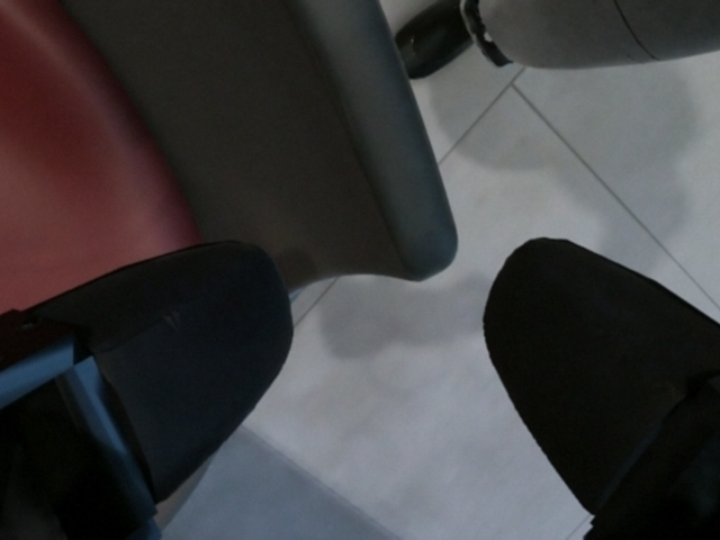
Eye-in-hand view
Question: Does point x=179, y=19 appear deeper in the image than point x=213, y=448?
Answer: yes

Question: What's the depth of point x=444, y=302 in this frame?
Answer: 0.972 m

Question: Say the depth of point x=388, y=452.
Answer: 1.016 m

Question: What's the as-the-crow-flies distance from point x=179, y=19 to point x=530, y=451?
Answer: 1.023 m

Question: Compute the depth of point x=530, y=451 in camera coordinates.
Answer: 1.064 m

Question: What's the depth to point x=358, y=299?
Answer: 0.946 m

Question: Next, the distance between point x=388, y=452 and point x=358, y=299.
Answer: 0.249 m

